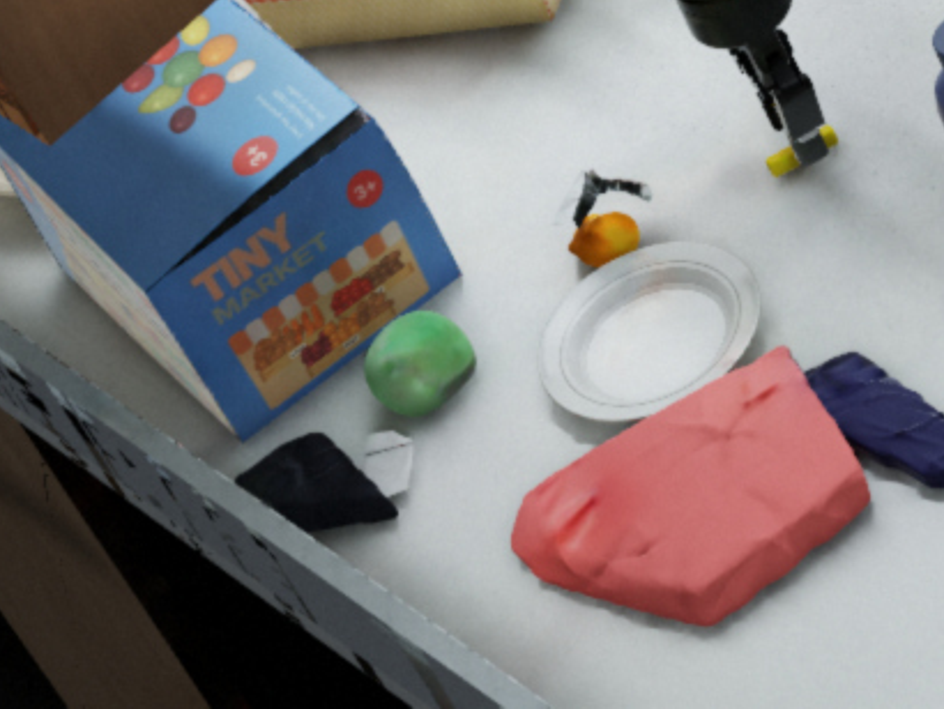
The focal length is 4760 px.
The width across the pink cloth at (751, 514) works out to 20 cm.
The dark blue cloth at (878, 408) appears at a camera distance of 307 cm.
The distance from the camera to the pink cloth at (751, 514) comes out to 303 cm.
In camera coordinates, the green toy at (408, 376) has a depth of 323 cm.
